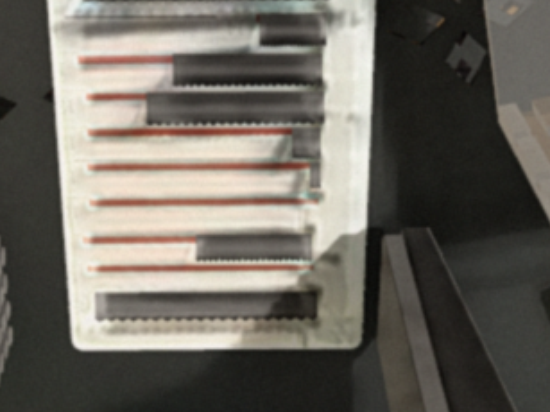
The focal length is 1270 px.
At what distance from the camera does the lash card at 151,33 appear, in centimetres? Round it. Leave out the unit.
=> 20
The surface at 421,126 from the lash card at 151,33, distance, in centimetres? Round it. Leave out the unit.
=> 5
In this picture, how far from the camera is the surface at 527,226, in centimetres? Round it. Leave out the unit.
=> 22
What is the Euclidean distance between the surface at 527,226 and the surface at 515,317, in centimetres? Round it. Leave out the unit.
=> 2
